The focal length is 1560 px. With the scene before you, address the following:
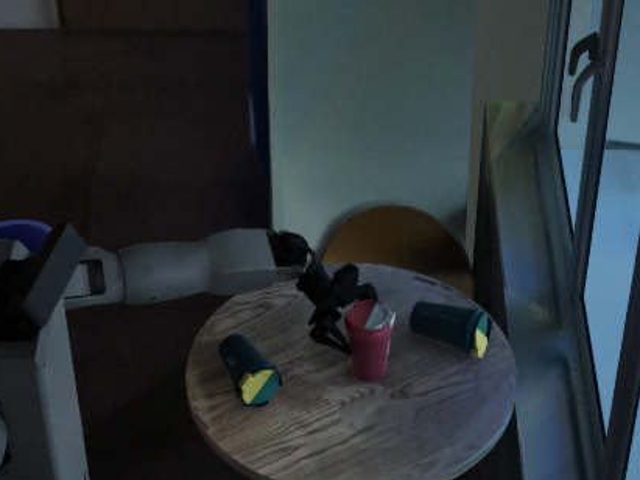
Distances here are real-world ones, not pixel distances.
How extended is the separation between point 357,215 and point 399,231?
98mm

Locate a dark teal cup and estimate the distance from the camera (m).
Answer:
(234, 351), 2.775 m

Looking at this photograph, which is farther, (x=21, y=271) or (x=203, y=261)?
(x=203, y=261)

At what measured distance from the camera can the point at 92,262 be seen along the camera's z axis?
272.4cm

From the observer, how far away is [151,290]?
272.1cm

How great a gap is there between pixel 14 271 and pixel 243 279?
2.705 ft

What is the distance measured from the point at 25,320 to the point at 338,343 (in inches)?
37.33

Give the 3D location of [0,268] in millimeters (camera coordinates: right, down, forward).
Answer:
(-414, 37, 2007)

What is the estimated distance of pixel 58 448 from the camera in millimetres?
2098

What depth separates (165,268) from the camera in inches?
107.14

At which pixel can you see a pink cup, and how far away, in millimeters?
(374, 362), 2772 millimeters

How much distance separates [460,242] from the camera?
11.086 ft

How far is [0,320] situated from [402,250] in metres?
1.53

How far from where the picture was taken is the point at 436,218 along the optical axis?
3378 mm

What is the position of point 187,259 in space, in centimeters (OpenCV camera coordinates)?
(-23.3, 3.4, 274.0)

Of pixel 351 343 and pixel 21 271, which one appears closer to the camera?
pixel 21 271

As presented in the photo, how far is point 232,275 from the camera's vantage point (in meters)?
2.76

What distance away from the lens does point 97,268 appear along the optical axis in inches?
106.69

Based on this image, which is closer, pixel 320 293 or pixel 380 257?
pixel 320 293
